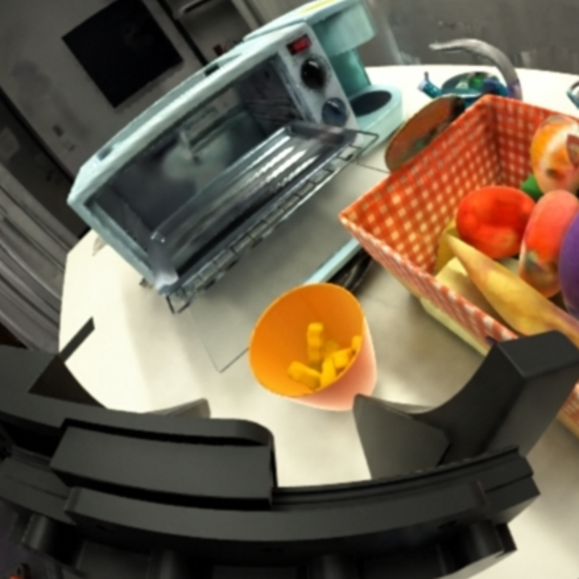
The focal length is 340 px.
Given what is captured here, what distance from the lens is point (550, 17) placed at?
18.46 inches

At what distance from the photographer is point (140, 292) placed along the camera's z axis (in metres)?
0.50

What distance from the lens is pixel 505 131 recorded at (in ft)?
0.74

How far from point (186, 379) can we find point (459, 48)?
449 mm

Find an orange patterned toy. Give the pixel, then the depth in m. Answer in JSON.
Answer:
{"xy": [555, 165], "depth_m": 0.156}

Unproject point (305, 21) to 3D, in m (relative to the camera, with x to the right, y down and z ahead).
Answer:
(0.019, -0.287, 0.279)

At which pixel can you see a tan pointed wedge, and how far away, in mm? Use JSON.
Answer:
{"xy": [492, 276], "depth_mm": 165}

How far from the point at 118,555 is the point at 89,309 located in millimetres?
646

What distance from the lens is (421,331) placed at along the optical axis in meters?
0.25

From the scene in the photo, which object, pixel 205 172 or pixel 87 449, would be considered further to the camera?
pixel 205 172

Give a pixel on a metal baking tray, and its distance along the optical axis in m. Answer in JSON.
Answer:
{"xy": [172, 244], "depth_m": 0.329}

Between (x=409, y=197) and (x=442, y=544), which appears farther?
(x=409, y=197)

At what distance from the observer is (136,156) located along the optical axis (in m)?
0.28

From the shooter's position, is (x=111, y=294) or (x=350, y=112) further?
(x=111, y=294)

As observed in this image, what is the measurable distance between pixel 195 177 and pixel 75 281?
1.544 ft

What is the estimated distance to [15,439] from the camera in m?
0.04

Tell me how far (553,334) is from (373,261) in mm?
268

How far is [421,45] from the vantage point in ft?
3.00

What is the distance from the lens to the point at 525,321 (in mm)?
156

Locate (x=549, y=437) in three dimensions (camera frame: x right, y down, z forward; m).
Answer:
(0.163, 0.100, 0.155)
